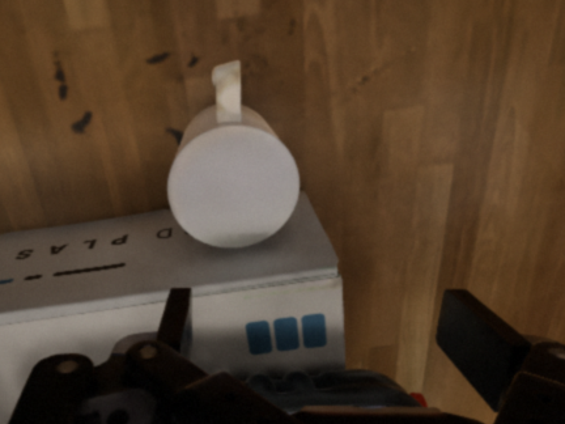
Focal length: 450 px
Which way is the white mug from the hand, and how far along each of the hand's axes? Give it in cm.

left: 1.8, up: 2.9, forward: 8.6

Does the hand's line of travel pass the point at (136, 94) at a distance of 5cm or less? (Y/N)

N

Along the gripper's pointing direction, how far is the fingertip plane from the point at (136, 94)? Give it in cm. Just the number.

16.2

